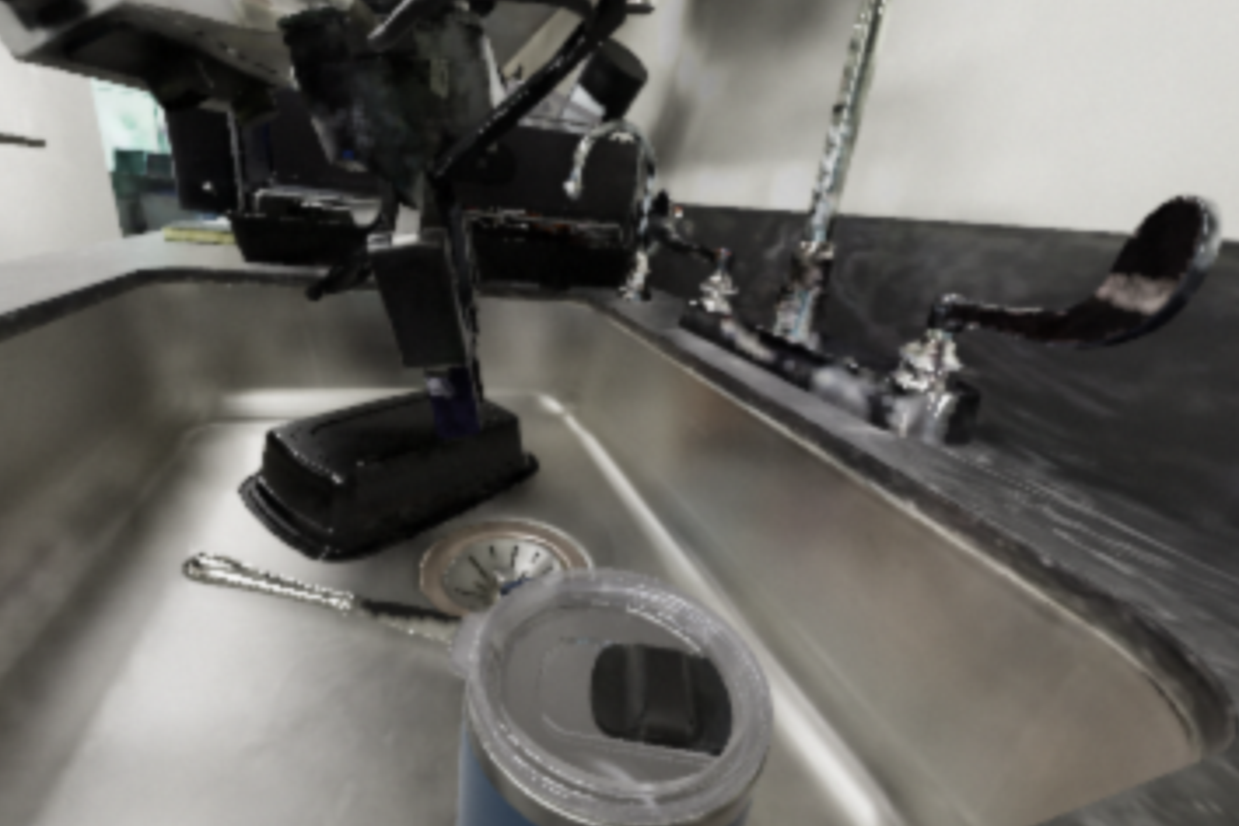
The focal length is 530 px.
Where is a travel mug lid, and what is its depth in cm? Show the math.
Pixel: (642, 698)
Endpoints: (556, 570), (682, 821)
Size in the image = sqrt((682 - 556)^2 + (821 - 570)^2) = 281 px
Real size ≈ 8.5 cm
Distance from the camera = focal length * real size / size in the image = 530 * 8.5 / 281 = 16.0 cm
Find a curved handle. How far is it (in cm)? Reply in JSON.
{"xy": [1195, 229], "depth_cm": 15.3}
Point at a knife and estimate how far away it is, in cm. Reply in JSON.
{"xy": [446, 624], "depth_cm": 30.3}
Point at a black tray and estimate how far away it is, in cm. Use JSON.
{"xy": [302, 495], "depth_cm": 36.1}
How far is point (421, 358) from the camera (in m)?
0.220
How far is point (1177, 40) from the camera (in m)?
0.234
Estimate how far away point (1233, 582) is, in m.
0.165
